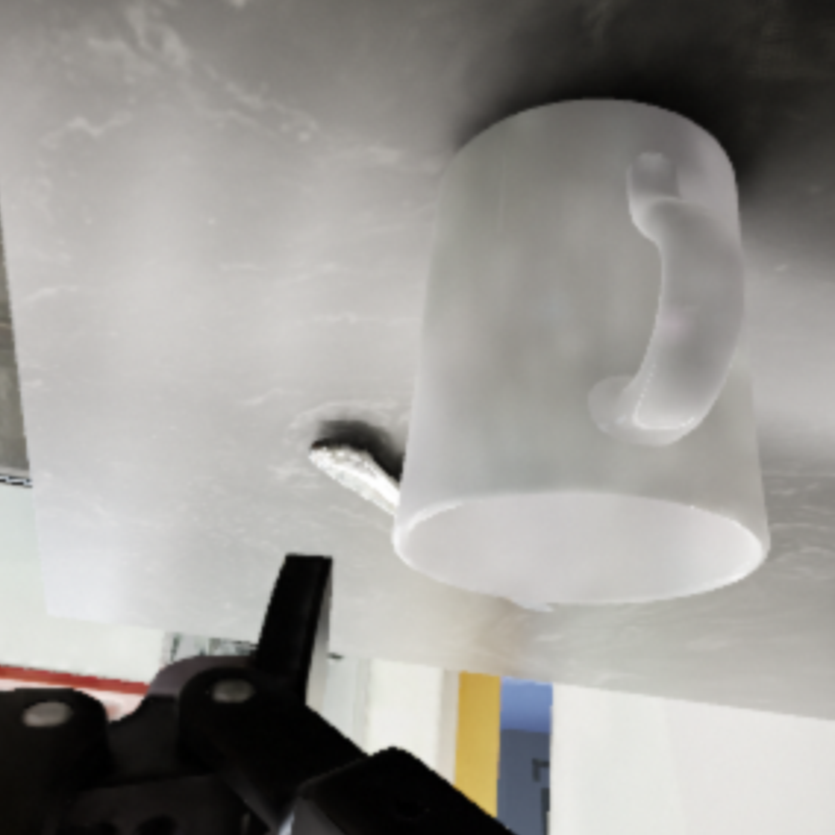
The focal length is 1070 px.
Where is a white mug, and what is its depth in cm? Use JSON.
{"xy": [568, 221], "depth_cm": 19.7}
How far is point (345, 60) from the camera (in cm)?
20.5
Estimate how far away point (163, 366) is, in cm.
33.5
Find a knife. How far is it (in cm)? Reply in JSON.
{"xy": [339, 454], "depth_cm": 36.9}
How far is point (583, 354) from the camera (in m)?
0.187
